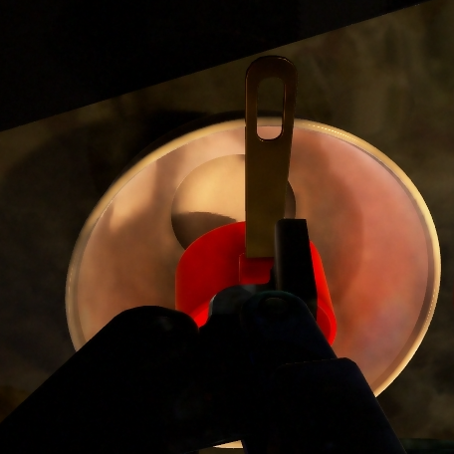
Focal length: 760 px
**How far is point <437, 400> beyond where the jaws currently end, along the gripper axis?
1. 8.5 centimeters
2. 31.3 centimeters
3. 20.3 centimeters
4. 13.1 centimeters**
4.

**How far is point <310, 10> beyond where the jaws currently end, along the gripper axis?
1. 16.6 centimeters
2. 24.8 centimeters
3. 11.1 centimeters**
3.

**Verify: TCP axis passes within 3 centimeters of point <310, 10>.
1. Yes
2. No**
2.

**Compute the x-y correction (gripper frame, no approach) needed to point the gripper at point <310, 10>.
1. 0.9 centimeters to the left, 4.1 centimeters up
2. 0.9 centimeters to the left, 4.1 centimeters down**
1.

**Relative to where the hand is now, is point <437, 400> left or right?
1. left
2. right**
2.

